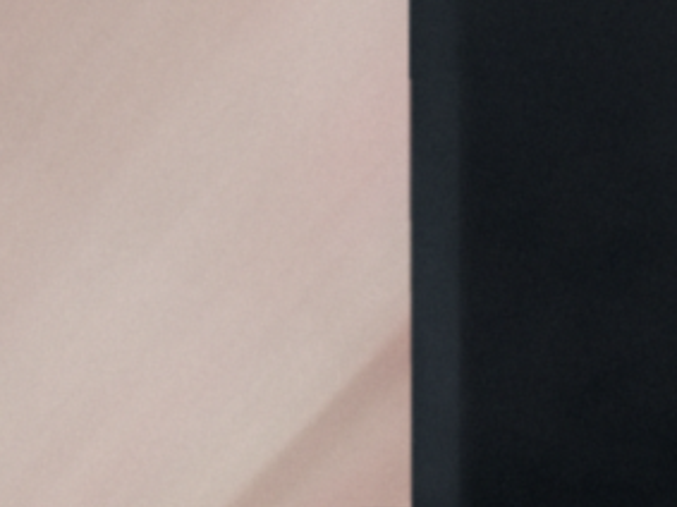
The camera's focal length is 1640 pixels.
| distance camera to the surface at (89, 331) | 25.2 centimeters. |
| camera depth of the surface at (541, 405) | 9.9 centimeters. |
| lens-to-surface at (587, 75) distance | 9.7 centimeters. |
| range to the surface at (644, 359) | 9.8 centimeters. |
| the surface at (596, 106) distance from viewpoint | 9.7 centimeters. |
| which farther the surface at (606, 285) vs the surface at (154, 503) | The surface at (154, 503). |
